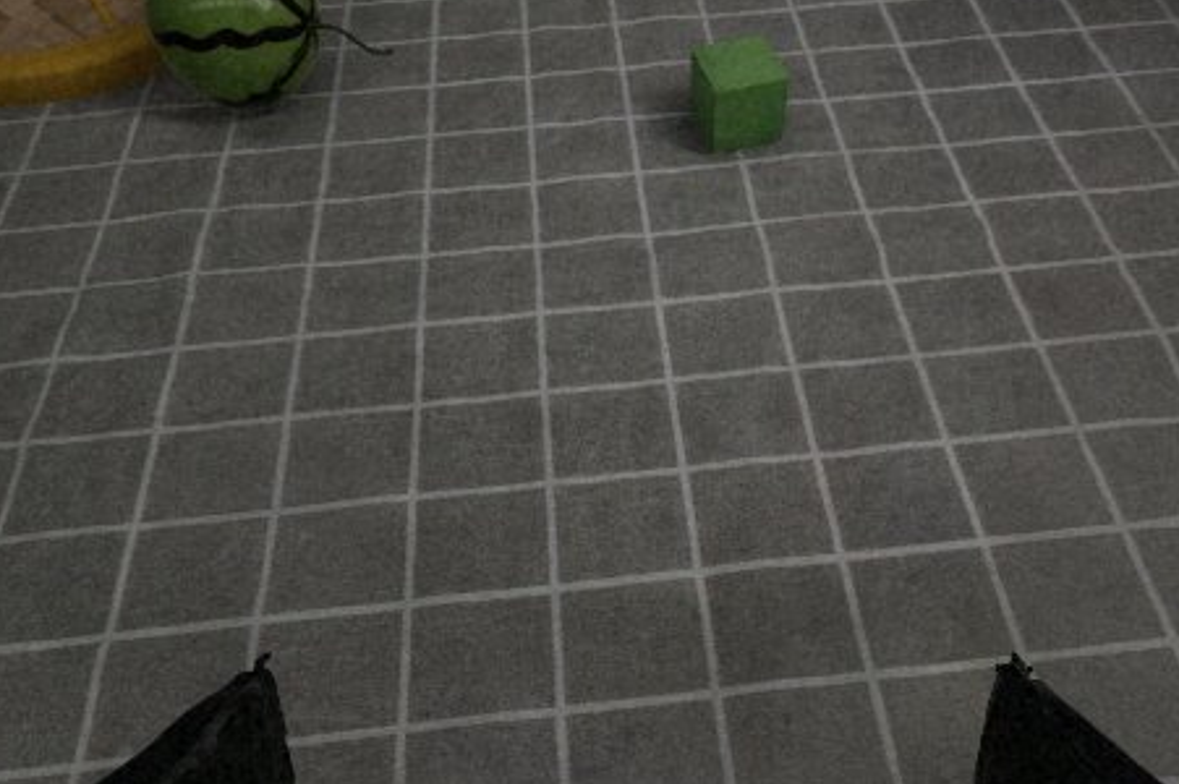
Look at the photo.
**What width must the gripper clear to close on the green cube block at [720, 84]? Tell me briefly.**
Just about 4.8 cm.

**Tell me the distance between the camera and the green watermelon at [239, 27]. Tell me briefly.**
About 36.8 cm from the camera.

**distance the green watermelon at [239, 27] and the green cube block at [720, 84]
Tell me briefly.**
21.0 cm

